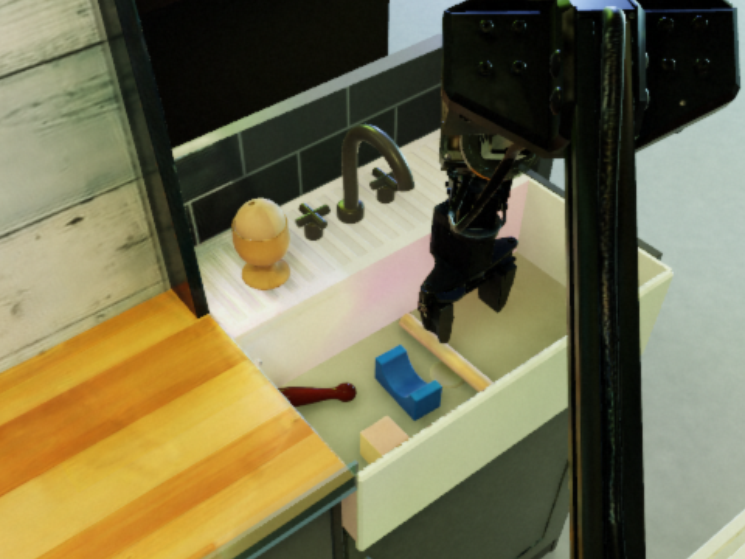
Input: Give your best guess for how wide the wooden ball is.
a: 6.6cm
b: 4.0cm
Output: b
Input: Guess how far the dark red bowling pin is from the lens.
a: 71.3cm
b: 36.1cm
Output: a
Input: How far is the wooden ball from where the picture was taken?
a: 36.5cm
b: 114.5cm
c: 64.7cm
d: 202.7cm
Output: c
Input: Could you tell me how far apart the wooden ball at (250, 218) and the wooden egg cup at (259, 253) really are?
a: 4.8cm
b: 3.1cm
Output: b
